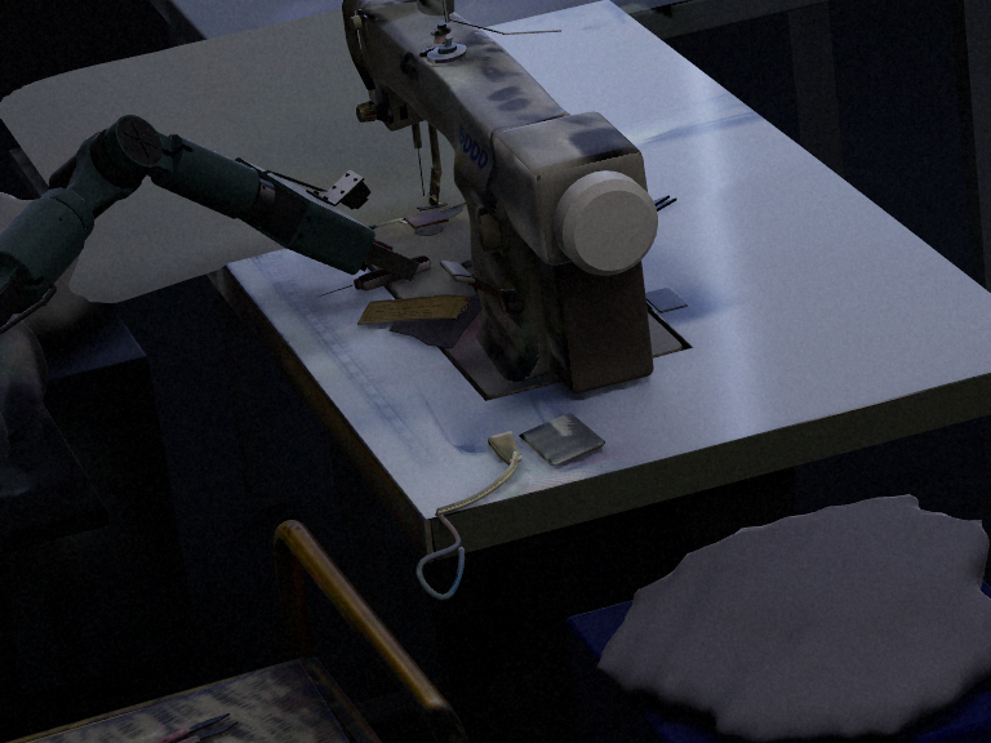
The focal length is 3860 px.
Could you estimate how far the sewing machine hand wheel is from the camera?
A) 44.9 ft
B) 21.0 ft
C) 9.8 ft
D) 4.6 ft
C)
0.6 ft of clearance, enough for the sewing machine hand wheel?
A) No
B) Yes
B)
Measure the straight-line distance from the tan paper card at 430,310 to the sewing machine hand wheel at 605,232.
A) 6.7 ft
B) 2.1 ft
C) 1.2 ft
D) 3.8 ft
C)
